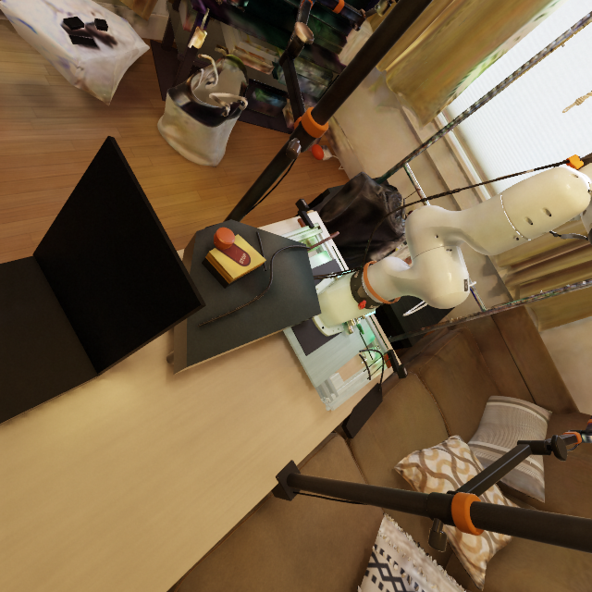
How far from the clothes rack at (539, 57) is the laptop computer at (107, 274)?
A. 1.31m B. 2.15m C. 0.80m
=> A
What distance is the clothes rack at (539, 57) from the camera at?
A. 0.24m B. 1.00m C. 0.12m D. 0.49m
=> B
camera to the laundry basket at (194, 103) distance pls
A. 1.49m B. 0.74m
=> A
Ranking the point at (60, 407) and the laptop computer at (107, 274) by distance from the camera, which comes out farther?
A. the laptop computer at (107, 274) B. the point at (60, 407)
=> B
